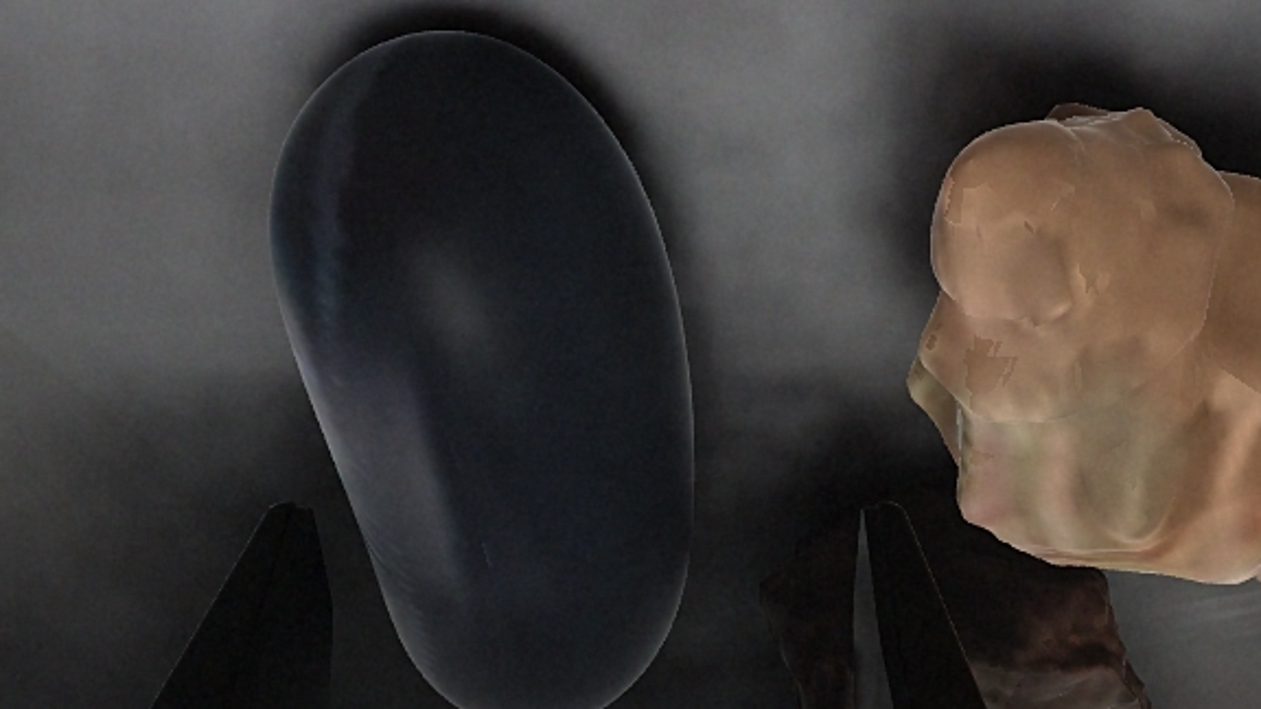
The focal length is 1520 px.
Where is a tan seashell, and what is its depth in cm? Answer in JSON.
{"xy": [1222, 440], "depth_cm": 8.6}
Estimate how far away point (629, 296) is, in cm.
9.2
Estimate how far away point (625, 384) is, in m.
0.093
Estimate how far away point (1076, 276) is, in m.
0.079
